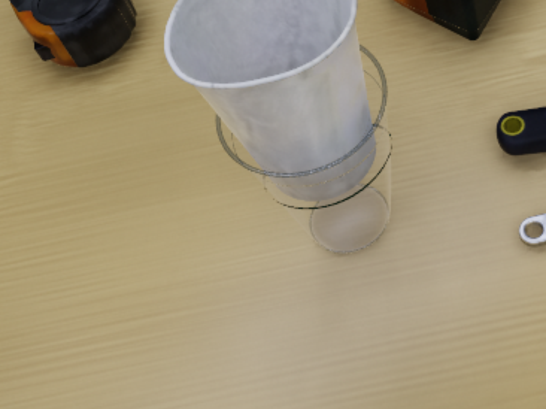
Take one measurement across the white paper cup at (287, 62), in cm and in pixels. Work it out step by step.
Actual size: about 8.4 cm
Edge pixels: (179, 76), (360, 54)
Size in pixels = sqrt((360 - 179)^2 + (76 - 54)^2) = 182 px
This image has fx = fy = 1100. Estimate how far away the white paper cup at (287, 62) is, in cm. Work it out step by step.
Distance = focal length * actual size / size in pixels = 1100 * 8.4 / 182 = 50.8 cm
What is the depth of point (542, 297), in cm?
59.9
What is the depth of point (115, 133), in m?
0.715
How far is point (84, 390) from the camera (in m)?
0.615
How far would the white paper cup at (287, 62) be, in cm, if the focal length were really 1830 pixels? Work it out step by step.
Distance = focal length * actual size / size in pixels = 1830 * 8.4 / 182 = 84.5 cm
